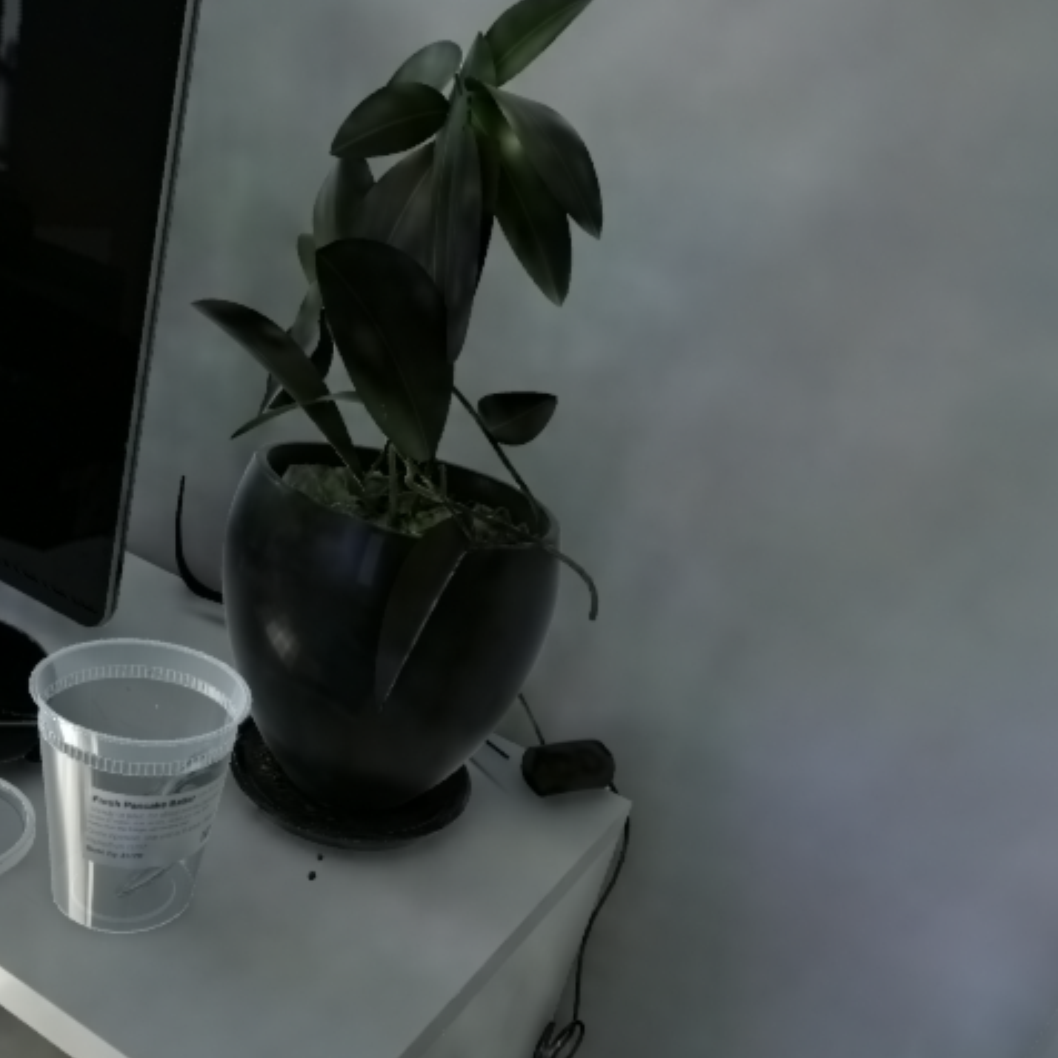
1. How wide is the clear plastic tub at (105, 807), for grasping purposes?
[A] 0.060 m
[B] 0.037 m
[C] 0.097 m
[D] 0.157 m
[C] 0.097 m
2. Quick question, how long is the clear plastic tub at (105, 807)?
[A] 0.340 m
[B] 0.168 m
[B] 0.168 m
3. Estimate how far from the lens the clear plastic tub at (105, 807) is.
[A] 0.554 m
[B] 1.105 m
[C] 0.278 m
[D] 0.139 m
[A] 0.554 m
